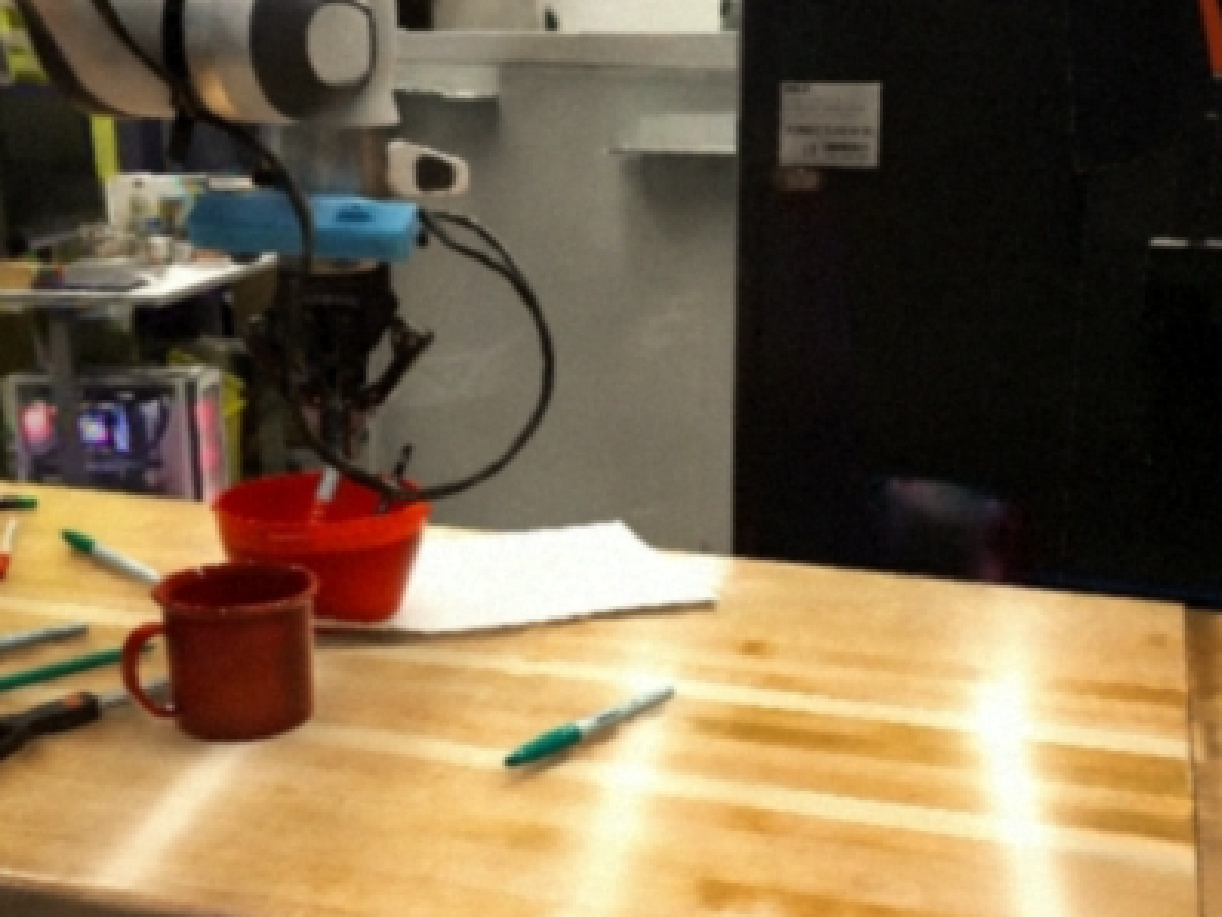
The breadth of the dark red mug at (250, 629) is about 10.2 cm.
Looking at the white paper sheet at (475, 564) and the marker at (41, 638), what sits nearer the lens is the marker.
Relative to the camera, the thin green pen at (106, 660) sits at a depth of 98.4 cm.
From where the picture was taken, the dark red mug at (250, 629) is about 86.6 cm away.
